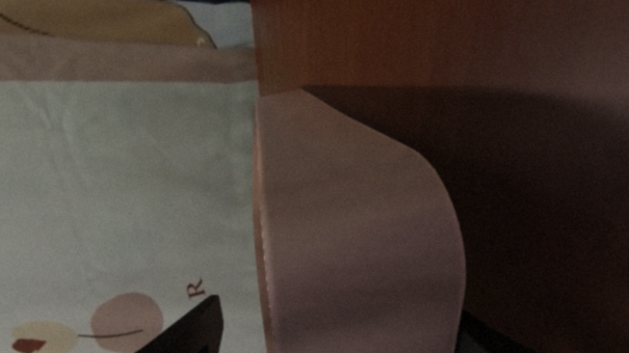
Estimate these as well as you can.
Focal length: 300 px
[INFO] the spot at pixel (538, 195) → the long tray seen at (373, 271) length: 7.2 cm.
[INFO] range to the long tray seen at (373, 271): 6.4 cm.
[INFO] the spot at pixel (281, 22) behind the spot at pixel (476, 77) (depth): 19.6 cm.
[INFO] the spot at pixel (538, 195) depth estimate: 10.0 cm.
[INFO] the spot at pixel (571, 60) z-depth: 8.5 cm.
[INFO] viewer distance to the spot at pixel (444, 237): 6.5 cm.
